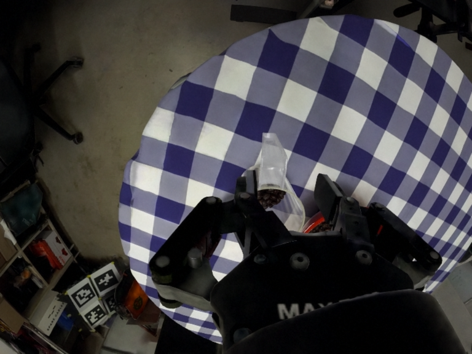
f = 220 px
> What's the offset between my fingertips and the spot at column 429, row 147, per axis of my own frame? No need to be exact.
Right 11 inches; up 0 inches; forward 5 inches.
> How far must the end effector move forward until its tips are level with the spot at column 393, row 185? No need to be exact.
About 5 inches.
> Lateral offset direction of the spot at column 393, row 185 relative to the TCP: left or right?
Right.
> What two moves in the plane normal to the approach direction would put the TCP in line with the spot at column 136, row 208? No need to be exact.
Left 8 inches; down 5 inches.
